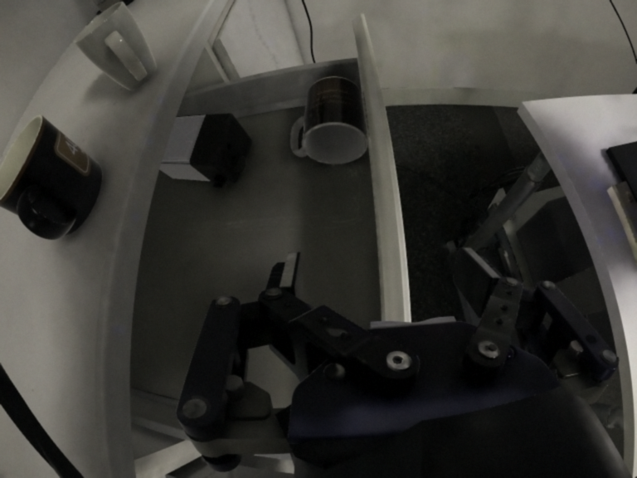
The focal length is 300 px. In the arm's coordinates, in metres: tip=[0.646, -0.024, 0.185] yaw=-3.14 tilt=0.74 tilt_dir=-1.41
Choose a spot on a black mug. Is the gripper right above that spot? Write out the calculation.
Black mug: pixel (60, 190)
Spot straight below the gripper: (374, 300)
Error right in the image: about -0.253 m
Error up in the image: about 0.057 m
Image right, in the arm's axes = (cos(yaw), sin(yaw)) = (cos(-3.14), sin(-3.14)) = (-1.000, -0.002)
Image up, in the arm's axes = (-sin(yaw), cos(yaw)) = (0.002, -1.000)
Move = error right * image right + error up * image up = -0.253 * (-1.000, -0.002) + 0.057 * (0.002, -1.000) = (0.253, -0.056) m
Target = tip + move = (0.646, -0.024) + (0.253, -0.056) = (0.899, -0.080) m
Distance to move = sqrt(0.253^2 + (-0.056)^2) = 0.259 m
Lined up (within 0.02 m)? 0.259 >= 0.02, so no
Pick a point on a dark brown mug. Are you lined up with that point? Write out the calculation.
Dark brown mug: pixel (327, 128)
Spot straight below the gripper: (374, 300)
Error right in the image: about -0.052 m
Error up in the image: about 0.265 m
Image right, in the arm's axes = (cos(yaw), sin(yaw)) = (cos(-3.14), sin(-3.14)) = (-1.000, -0.002)
Image up, in the arm's axes = (-sin(yaw), cos(yaw)) = (0.002, -1.000)
Move = error right * image right + error up * image up = -0.052 * (-1.000, -0.002) + 0.265 * (0.002, -1.000) = (0.053, -0.265) m
Target = tip + move = (0.646, -0.024) + (0.053, -0.265) = (0.699, -0.289) m
Distance to move = sqrt(0.053^2 + (-0.265)^2) = 0.270 m
Lined up (within 0.02 m)? 0.270 >= 0.02, so no
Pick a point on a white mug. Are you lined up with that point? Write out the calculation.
White mug: pixel (117, 59)
Spot straight below the gripper: (374, 300)
Error right in the image: about -0.245 m
Error up in the image: about 0.216 m
Image right, in the arm's axes = (cos(yaw), sin(yaw)) = (cos(-3.14), sin(-3.14)) = (-1.000, -0.002)
Image up, in the arm's axes = (-sin(yaw), cos(yaw)) = (0.002, -1.000)
Move = error right * image right + error up * image up = -0.245 * (-1.000, -0.002) + 0.216 * (0.002, -1.000) = (0.245, -0.216) m
Target = tip + move = (0.646, -0.024) + (0.245, -0.216) = (0.891, -0.240) m
Distance to move = sqrt(0.245^2 + (-0.216)^2) = 0.327 m
Lined up (within 0.02 m)? 0.327 >= 0.02, so no
